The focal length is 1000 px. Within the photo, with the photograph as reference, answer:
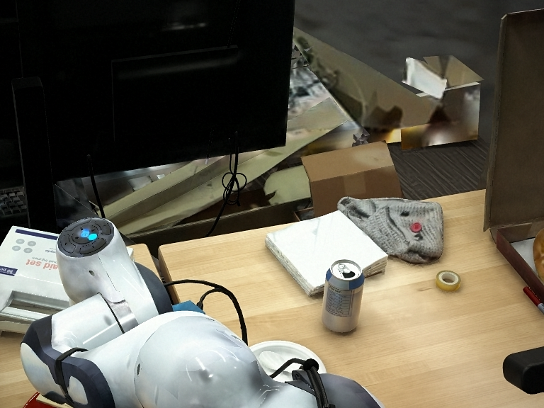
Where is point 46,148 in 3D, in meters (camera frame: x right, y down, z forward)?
(-0.488, -0.120, 2.159)

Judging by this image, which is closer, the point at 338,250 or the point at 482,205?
the point at 338,250

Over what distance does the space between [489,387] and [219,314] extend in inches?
18.83

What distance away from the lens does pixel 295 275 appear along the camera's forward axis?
5.987 ft

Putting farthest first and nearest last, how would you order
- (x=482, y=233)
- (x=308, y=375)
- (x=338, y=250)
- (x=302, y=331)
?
(x=482, y=233) → (x=338, y=250) → (x=302, y=331) → (x=308, y=375)

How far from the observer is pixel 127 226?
3.27 m

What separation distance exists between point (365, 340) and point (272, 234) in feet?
0.95

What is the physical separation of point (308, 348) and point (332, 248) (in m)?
0.23

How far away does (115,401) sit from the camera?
0.97 m

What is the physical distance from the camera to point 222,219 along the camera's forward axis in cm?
325.8

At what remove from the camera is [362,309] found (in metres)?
1.79

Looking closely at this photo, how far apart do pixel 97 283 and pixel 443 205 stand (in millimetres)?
1052

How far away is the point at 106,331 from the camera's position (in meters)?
1.13

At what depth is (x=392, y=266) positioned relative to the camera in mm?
1885

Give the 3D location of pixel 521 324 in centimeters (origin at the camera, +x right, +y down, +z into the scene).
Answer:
(44.4, 21.5, 177.5)

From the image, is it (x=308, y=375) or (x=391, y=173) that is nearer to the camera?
(x=308, y=375)

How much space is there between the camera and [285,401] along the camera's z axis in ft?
2.78
